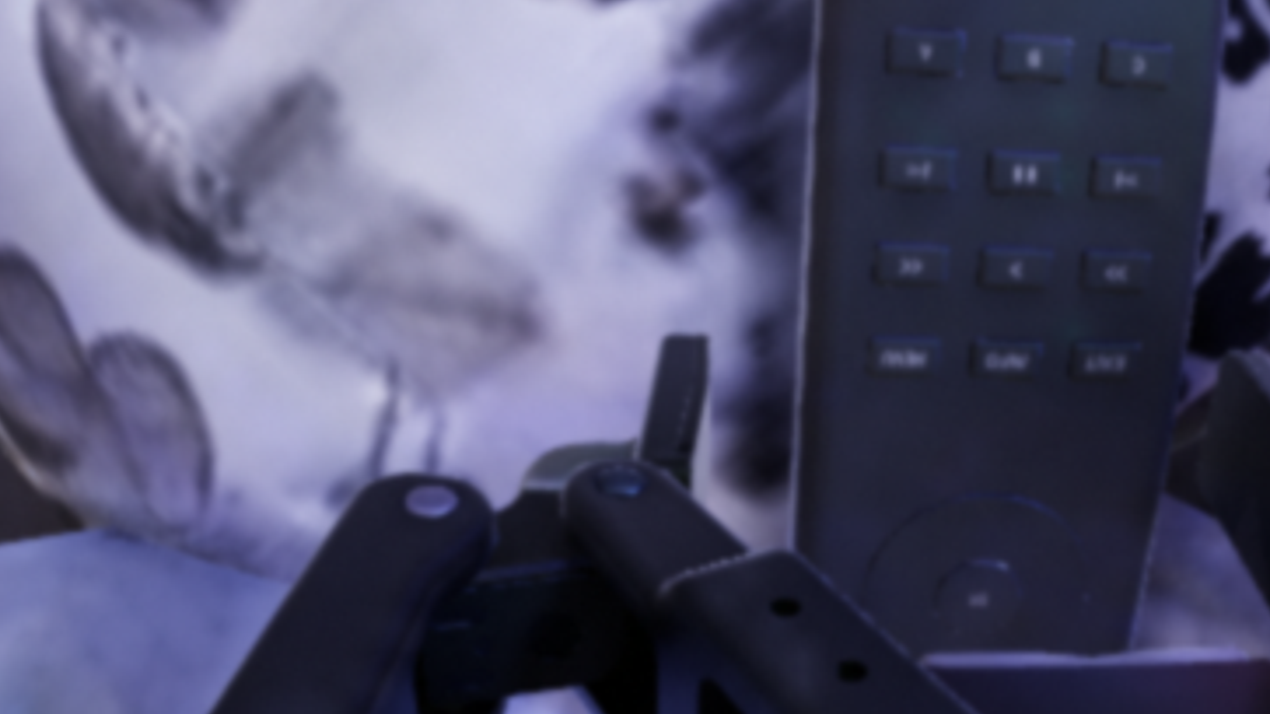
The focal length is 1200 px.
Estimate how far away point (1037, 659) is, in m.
0.095
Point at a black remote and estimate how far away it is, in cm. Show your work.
Position in the image: (1030, 309)
Opposite edges: (805, 245), (1195, 275)
Apparent size = √((1195 − 805)² + (275 − 245)²) = 391 px
True size ≈ 5.0 cm
Distance from the camera = focal length × true size / apparent size = 1200 × 5.0 / 391 = 15.3 cm
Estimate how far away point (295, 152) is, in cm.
15.6
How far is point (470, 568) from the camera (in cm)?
10.4
